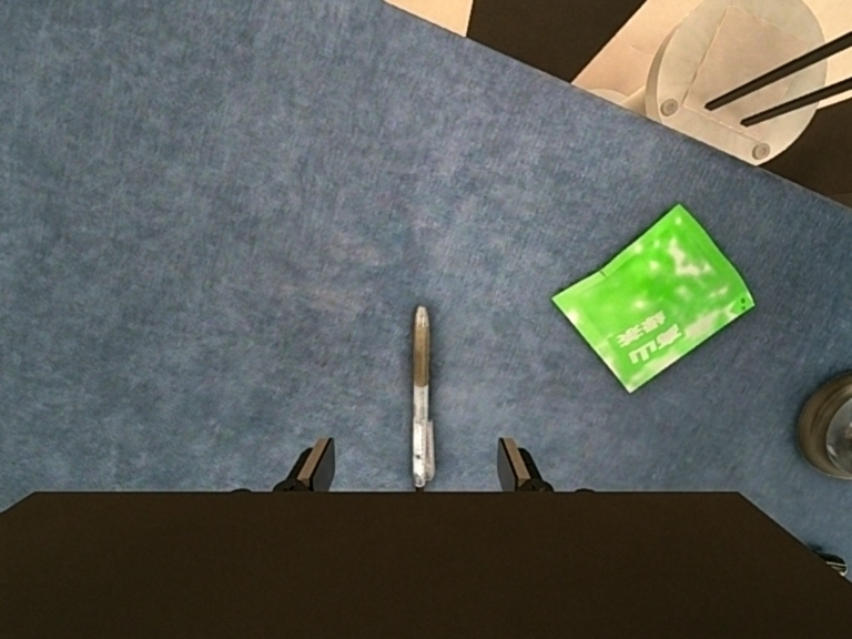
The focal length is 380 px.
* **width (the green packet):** 0.101 meters.
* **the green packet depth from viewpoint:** 0.254 meters.
